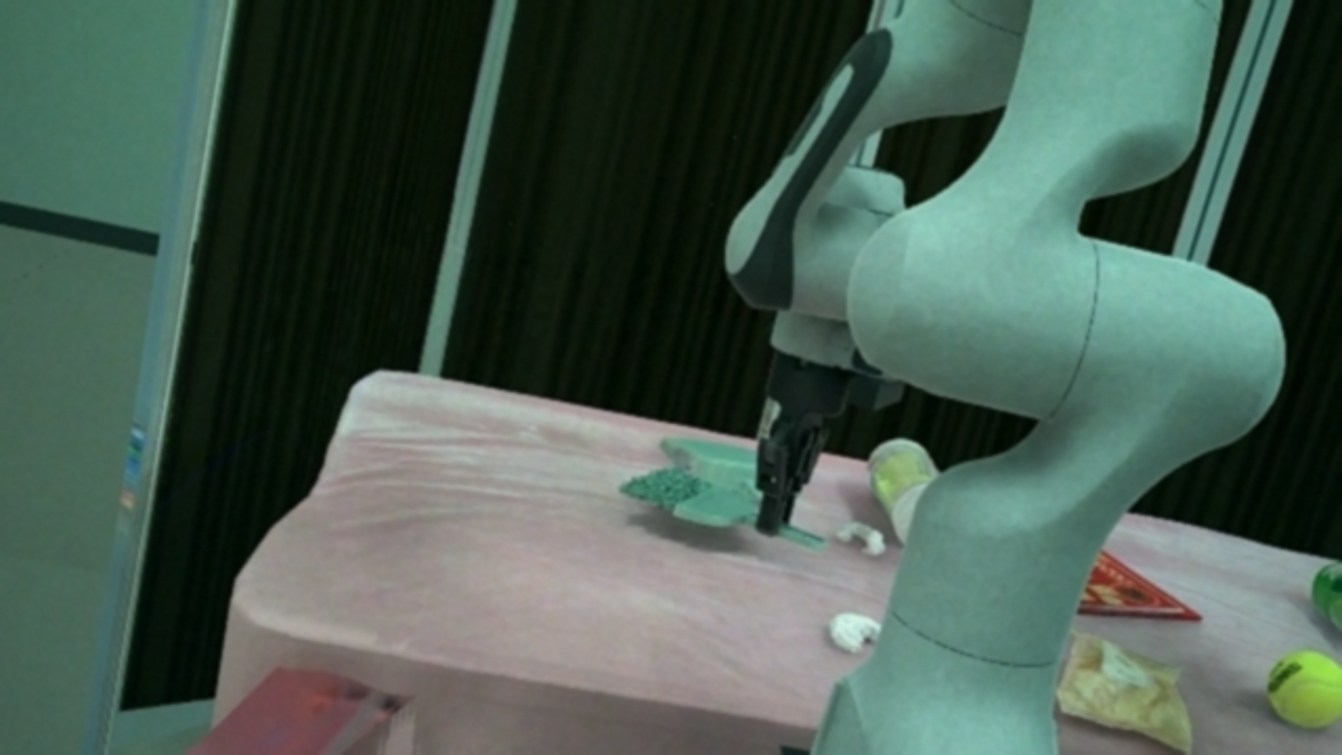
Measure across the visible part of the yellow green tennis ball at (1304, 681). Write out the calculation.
Real span ≈ 6.7 cm
Opposite edges: (1304, 650), (1304, 727)
Apparent span = 727 − 650 = 77 px
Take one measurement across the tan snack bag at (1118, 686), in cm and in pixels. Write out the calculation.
Real span ≈ 10.1 cm
Opposite edges: (1065, 669), (1186, 709)
Apparent span = √((1186 − 1065)² + (709 − 669)²) = 127 px
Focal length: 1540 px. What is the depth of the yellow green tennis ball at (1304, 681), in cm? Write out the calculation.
Distance from the camera = focal length × real span ÷ apparent span = 1540 × 6.7 ÷ 77 = 134.0 cm
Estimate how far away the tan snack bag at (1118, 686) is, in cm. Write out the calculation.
Distance from the camera = focal length × real span ÷ apparent span = 1540 × 10.1 ÷ 127 = 122.5 cm
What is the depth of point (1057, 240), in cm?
86.6
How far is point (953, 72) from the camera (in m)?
1.15
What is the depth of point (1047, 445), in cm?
91.7
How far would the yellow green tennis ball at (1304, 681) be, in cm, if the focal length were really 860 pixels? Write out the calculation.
Distance from the camera = focal length × real span ÷ apparent span = 860 × 6.7 ÷ 77 = 74.8 cm
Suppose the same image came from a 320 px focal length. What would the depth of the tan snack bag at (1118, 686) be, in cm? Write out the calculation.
Distance from the camera = focal length × real span ÷ apparent span = 320 × 10.1 ÷ 127 = 25.4 cm
